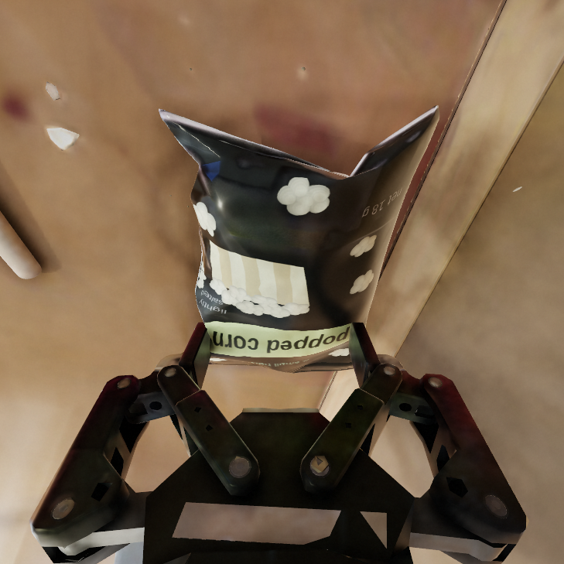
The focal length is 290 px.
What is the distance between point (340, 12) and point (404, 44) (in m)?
0.04

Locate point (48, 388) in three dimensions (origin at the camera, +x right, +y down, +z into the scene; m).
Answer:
(-0.153, 0.070, 0.187)

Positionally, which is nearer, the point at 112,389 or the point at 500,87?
the point at 112,389

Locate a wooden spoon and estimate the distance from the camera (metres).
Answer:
(11, 254), 0.133 metres

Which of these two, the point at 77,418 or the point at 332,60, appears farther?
the point at 77,418

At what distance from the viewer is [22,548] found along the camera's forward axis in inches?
10.71

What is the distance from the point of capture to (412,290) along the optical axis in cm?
18.2

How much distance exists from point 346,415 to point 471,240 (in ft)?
0.38

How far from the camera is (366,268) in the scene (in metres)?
0.15

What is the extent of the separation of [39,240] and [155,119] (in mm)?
83

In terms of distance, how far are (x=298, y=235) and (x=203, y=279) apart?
0.06m

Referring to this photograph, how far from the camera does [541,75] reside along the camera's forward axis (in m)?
0.12

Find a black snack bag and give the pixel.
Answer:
[261, 235]

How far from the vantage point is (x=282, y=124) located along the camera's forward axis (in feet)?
0.47

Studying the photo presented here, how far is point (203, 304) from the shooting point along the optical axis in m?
0.16

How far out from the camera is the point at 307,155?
0.509 ft

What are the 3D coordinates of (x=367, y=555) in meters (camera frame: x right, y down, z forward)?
(0.021, 0.069, 0.071)

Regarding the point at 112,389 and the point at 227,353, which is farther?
the point at 227,353

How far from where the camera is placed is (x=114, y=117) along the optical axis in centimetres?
12.5
